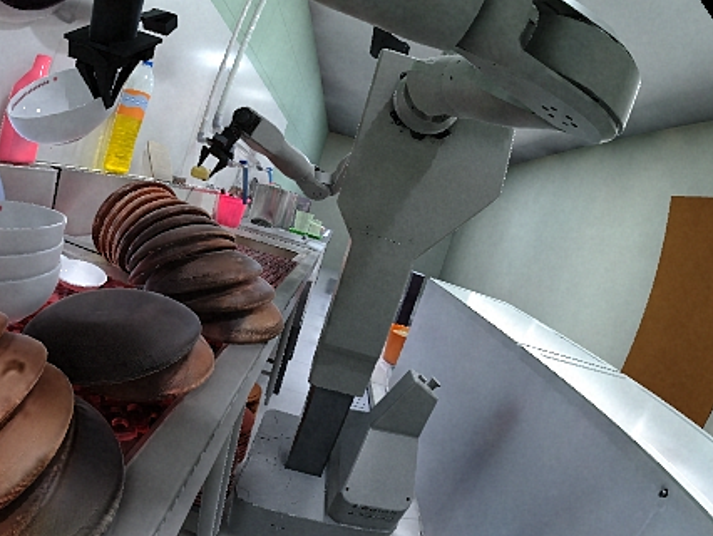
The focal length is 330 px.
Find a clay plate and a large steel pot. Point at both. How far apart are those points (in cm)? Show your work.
Clay plate: at (82, 337), depth ~ 22.6 cm
Large steel pot: at (268, 203), depth ~ 199.4 cm
Difference across the image ~ 53.1 cm
Depth difference = 199.4 - 22.6 = 176.8 cm
Straight-line distance = sqrt(difference across the image**2 + depth difference**2) = sqrt(53.1**2 + 176.8**2) = 184.6 cm
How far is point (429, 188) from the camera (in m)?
0.712
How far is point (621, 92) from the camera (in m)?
0.140
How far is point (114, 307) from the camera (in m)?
0.281
